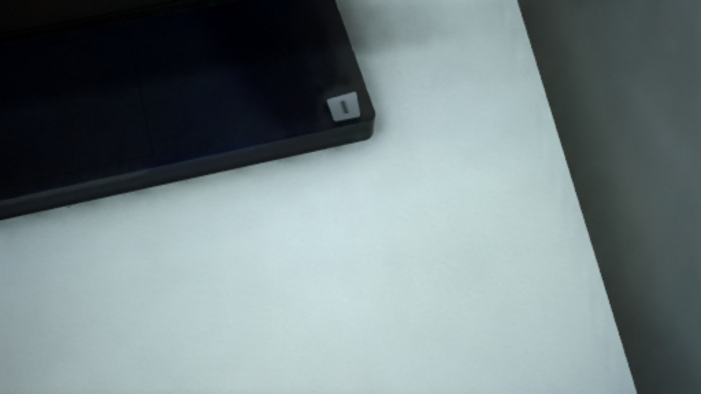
Pixel x=190, y=274 is how far from the camera?
A. 0.429 m
B. 0.209 m
C. 0.102 m
Answer: A
Hey, which is nearer the camera, pixel x=28, y=387 or pixel x=700, y=115?
A. pixel x=28, y=387
B. pixel x=700, y=115
Answer: A
quick check: pixel x=522, y=289 or pixel x=11, y=22 closer to cam?
A. pixel x=522, y=289
B. pixel x=11, y=22
Answer: B
the depth at pixel x=100, y=297?
A. 0.422 m
B. 0.194 m
Answer: A
is the camera less than 0.2 m away from pixel x=473, y=249
A. No
B. Yes
Answer: A
